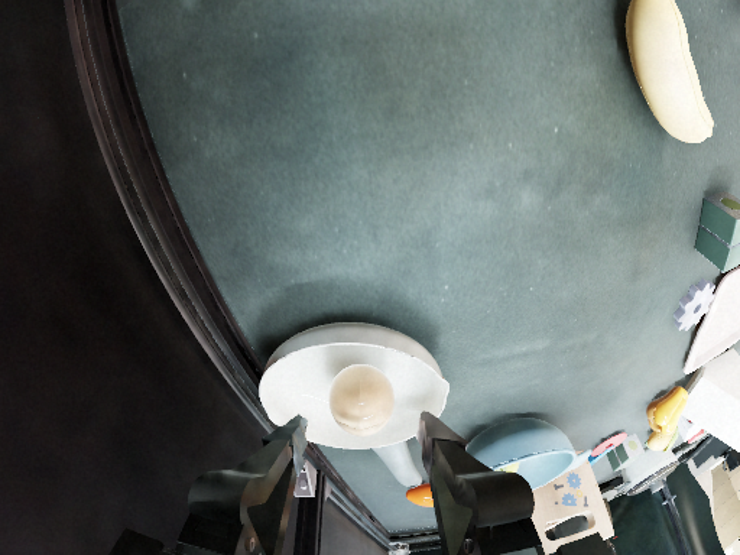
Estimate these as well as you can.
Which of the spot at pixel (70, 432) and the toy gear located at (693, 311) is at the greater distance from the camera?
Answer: The toy gear located at (693, 311)
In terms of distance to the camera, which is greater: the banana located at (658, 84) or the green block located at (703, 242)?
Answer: The green block
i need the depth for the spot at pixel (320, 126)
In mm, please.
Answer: Roughly 132 mm
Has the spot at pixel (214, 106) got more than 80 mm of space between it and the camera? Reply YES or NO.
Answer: YES
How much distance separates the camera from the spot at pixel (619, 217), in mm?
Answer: Roughly 154 mm
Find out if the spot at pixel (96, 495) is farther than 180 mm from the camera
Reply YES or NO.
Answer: NO
